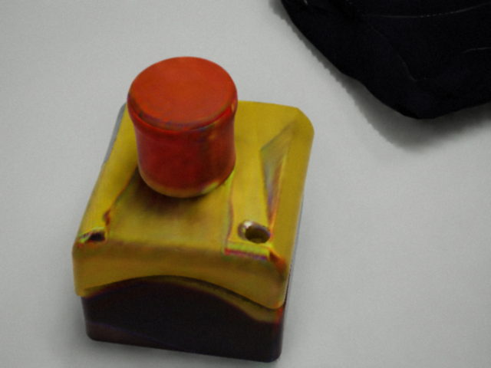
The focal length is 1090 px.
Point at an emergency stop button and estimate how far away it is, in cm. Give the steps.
Location: (182, 240)
Opposite edges: (92, 191), (300, 222)
Size in pixels = √((300 − 92)² + (222 − 191)²) = 210 px
Physical size ≈ 7.6 cm
Depth = focal length × physical size ÷ size in pixels = 1090 × 7.6 ÷ 210 = 39.4 cm
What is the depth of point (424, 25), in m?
0.491
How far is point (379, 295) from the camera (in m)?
0.427
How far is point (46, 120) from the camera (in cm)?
49.0
